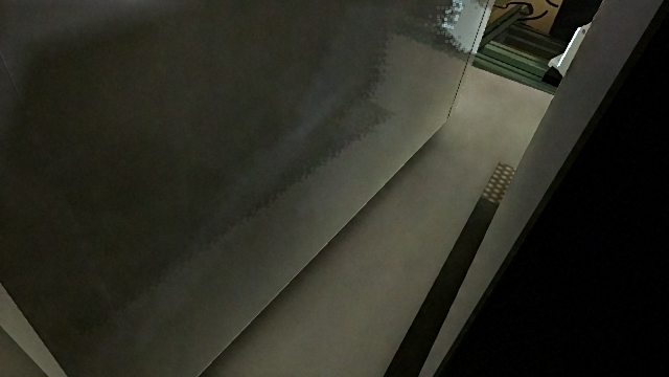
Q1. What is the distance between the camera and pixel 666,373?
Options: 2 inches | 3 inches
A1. 3 inches

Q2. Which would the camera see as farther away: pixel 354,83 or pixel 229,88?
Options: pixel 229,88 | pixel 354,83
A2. pixel 354,83

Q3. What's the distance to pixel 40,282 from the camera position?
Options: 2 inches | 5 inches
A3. 5 inches

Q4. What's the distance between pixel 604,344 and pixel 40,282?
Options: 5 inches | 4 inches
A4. 5 inches

